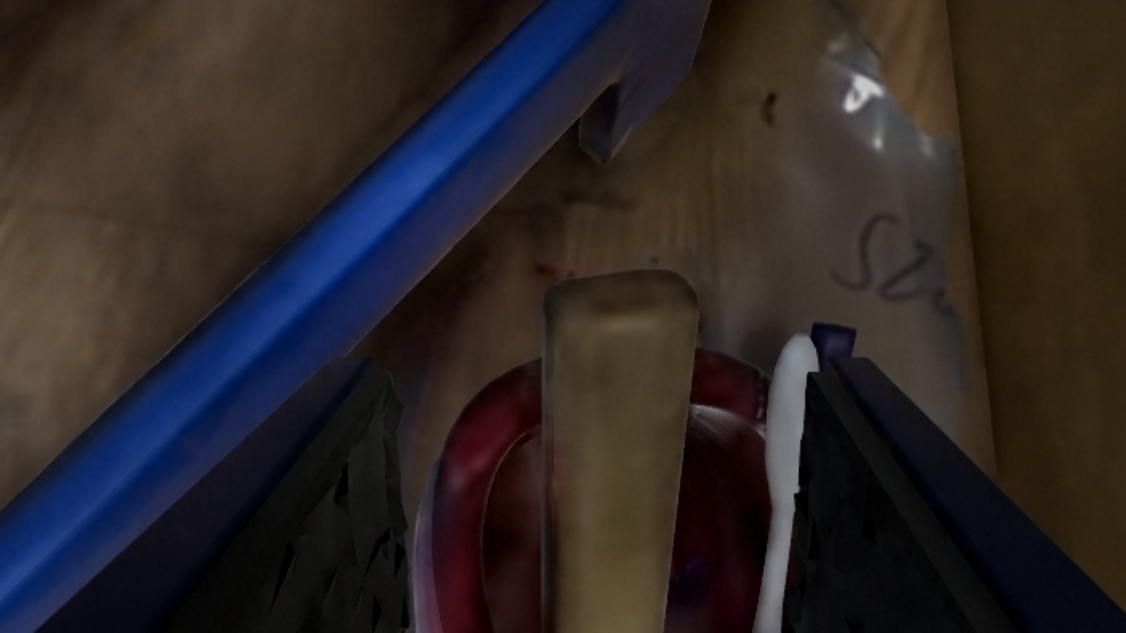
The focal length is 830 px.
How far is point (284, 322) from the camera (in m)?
0.120
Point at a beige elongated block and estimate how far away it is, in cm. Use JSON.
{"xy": [603, 369], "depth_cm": 11.0}
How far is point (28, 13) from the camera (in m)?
0.221
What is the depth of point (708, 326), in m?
0.222
